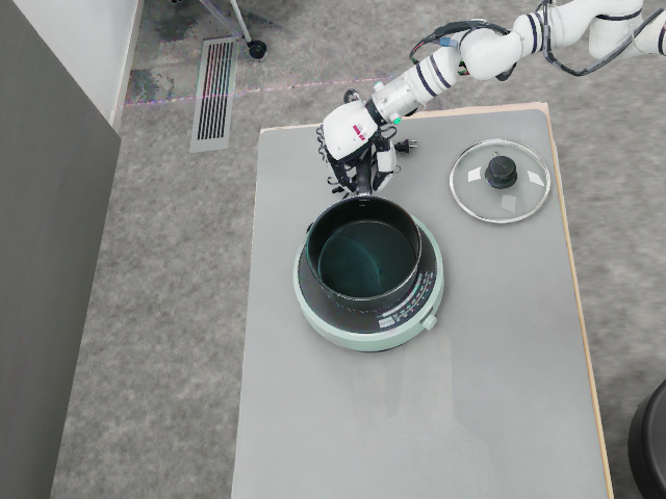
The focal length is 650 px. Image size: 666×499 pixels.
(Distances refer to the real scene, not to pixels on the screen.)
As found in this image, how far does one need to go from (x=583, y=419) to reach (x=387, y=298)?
0.373m

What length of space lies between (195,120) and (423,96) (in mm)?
1639

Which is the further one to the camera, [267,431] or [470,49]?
[267,431]

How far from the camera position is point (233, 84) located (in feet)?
8.327

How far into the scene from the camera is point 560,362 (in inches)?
43.71

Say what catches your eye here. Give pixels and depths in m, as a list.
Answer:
- wheeled furniture (255, 47): 2.533 m
- black pot (341, 250): 1.174 m
- clear glass pot lid (495, 195): 1.246 m

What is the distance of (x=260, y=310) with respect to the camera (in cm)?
123.3

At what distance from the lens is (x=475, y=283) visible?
3.929 feet

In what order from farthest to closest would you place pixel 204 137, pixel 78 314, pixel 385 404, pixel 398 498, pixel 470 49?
1. pixel 204 137
2. pixel 78 314
3. pixel 385 404
4. pixel 398 498
5. pixel 470 49

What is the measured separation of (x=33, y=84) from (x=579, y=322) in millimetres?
1654

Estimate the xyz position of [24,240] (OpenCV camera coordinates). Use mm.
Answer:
(-872, -25, 1846)

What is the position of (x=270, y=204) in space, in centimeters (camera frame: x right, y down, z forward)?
(-12.9, -9.3, 134.0)

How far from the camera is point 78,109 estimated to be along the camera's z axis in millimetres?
2183

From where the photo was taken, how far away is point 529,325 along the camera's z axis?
114.7 centimetres

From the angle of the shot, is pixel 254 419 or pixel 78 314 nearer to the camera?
pixel 254 419

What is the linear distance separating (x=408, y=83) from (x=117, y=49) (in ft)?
6.253

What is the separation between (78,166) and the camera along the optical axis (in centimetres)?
216.4

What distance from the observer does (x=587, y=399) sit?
3.530 ft
